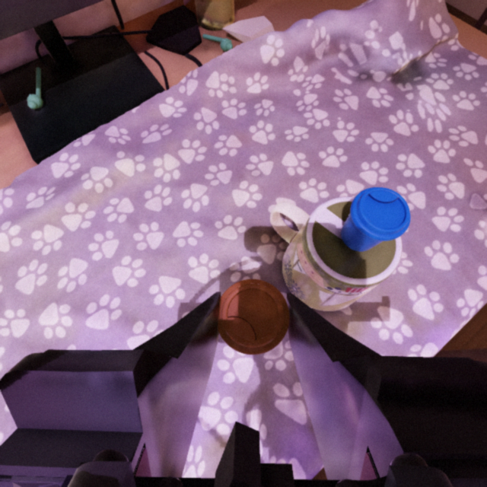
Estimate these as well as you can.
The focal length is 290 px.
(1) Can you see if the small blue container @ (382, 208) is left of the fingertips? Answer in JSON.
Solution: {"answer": false}
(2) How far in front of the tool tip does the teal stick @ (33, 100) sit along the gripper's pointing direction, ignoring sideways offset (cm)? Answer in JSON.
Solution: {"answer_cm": 30.1}
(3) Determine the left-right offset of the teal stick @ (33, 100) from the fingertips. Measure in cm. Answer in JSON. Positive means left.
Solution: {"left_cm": 29.0}
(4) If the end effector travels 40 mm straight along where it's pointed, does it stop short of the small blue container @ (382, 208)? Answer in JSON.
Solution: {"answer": true}
